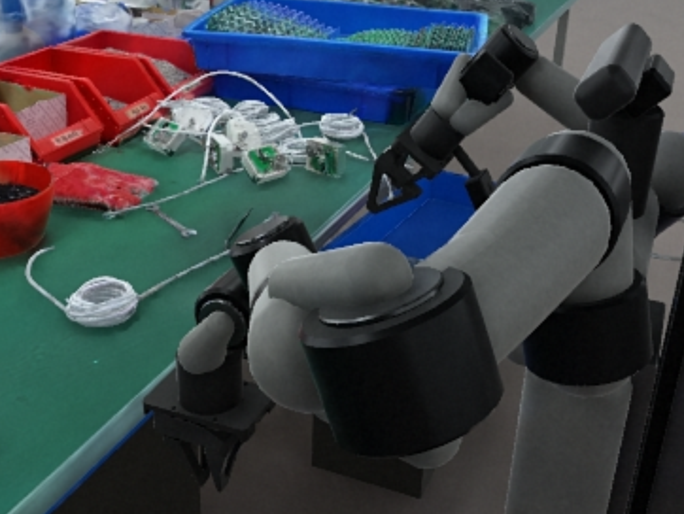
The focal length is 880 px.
<question>Can you tell if the red parts bin at column 144, row 93 is more than 0.8 m away from the camera? Return a boolean.</question>
<answer>true</answer>
<question>What distance separates the red parts bin at column 144, row 93 from the small white module at column 263, row 159 in meters?</question>
<answer>0.35</answer>
<question>ok so point column 386, row 123 and the small white module at column 263, row 159, which one is further away from the camera in this shot</question>
<answer>point column 386, row 123</answer>
<question>How far is point column 104, row 467 away from point column 216, row 14 in meters?</question>
<answer>0.95</answer>
<question>I need to know which is nearer the camera, point column 216, row 14 or point column 250, row 129.</question>
<answer>point column 250, row 129</answer>
<question>What depth would a depth sensor at the camera report for point column 216, row 452 in meters?</question>
<answer>0.77</answer>
<question>Check whether the distance from the camera to point column 297, row 70 is below 2.2 m. Return a boolean.</question>
<answer>true</answer>
